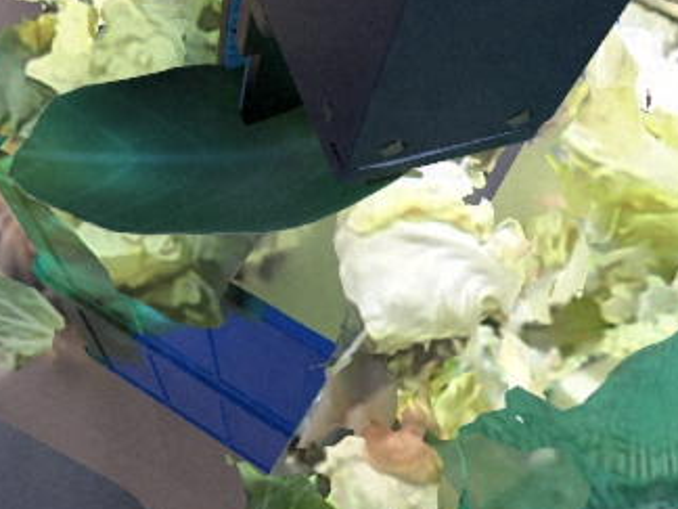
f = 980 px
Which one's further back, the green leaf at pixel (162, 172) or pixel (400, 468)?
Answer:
Pixel (400, 468).
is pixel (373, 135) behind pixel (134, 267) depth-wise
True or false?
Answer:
False.
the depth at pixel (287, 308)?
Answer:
79.4 centimetres.
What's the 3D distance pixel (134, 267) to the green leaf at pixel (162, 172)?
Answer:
48.3 centimetres.
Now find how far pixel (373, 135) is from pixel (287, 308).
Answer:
63.5 centimetres.
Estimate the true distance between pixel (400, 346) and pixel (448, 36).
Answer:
35.7 centimetres.
